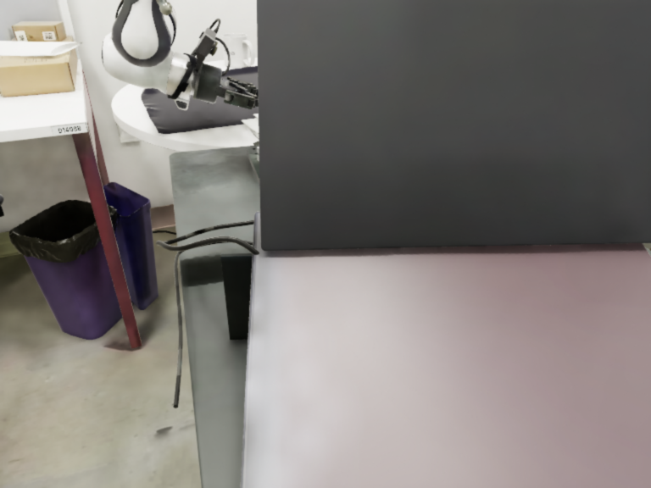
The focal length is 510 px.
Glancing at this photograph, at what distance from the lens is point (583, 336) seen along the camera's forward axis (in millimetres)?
389

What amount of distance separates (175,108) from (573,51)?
3.524 feet

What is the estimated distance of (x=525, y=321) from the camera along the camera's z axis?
39.7cm

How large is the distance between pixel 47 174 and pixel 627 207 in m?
2.058

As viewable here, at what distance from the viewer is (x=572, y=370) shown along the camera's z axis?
369mm

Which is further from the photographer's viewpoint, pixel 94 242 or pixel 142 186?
pixel 142 186

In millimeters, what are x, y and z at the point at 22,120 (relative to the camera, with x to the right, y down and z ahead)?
(-722, -294, 1223)

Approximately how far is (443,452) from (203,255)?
0.422 meters

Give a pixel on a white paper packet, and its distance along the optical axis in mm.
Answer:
[7,49], 1474 mm

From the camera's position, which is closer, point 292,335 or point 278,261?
point 292,335

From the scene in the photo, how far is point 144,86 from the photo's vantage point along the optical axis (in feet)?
3.442

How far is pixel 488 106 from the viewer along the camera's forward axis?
0.411m

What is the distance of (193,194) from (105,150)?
141.7 centimetres

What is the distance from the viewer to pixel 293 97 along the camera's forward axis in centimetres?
40.0

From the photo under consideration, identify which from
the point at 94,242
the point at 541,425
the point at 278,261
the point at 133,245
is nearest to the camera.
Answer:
the point at 541,425

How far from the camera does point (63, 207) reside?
1637 mm

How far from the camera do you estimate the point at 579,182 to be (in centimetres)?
43.1

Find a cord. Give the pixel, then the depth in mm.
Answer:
[180,341], 487 mm

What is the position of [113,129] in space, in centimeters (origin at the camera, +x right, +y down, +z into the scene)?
(-82.8, -44.8, 200.1)
